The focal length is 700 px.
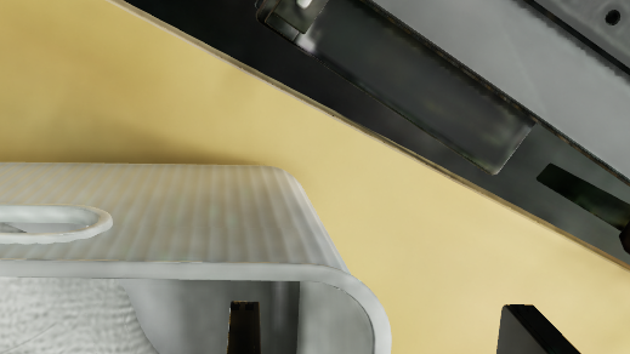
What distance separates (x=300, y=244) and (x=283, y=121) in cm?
13.2

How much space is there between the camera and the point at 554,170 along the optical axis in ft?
1.839

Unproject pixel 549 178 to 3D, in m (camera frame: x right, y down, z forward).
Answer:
(0.179, 0.003, 0.558)

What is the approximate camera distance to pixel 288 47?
3.552 ft

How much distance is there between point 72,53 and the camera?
0.330 metres

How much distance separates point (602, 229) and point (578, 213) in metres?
0.054

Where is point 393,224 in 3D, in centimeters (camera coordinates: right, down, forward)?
(4.1, 2.6, 37.0)

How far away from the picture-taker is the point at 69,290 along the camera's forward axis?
0.333 metres

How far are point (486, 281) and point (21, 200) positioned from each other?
245 mm

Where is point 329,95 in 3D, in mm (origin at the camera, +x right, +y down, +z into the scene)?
(20, -126, 1108)

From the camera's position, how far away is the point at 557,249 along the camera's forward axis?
0.384 meters

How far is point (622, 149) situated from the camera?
0.357m

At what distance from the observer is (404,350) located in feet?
1.282

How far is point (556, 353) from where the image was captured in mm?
139

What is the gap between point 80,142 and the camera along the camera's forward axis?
1.118 ft
